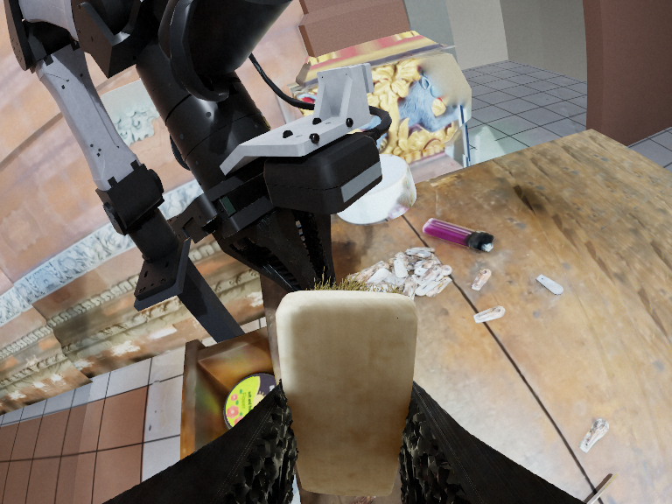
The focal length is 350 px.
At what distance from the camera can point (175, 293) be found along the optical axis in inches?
16.97

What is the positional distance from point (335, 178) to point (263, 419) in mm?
91

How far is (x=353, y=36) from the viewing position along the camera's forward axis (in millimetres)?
896

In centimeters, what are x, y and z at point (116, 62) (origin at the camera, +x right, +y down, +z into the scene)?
(-14.0, -12.1, 16.6)

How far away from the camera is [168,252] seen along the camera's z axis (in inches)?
18.81

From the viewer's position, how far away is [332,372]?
75 mm

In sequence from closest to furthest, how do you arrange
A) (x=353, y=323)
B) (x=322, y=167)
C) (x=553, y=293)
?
(x=353, y=323)
(x=322, y=167)
(x=553, y=293)

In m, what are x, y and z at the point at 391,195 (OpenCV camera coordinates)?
(0.062, -0.063, 0.380)

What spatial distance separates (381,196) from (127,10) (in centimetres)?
30.3

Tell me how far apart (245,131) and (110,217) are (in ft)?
1.15

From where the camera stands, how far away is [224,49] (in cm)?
14.2

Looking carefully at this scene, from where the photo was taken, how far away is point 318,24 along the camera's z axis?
2.800ft

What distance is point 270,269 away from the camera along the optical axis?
22.6 centimetres

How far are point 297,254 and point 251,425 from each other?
13.9 cm

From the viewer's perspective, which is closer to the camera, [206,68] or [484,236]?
[206,68]

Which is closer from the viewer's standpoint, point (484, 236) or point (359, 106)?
point (359, 106)

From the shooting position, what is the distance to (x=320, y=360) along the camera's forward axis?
0.242ft
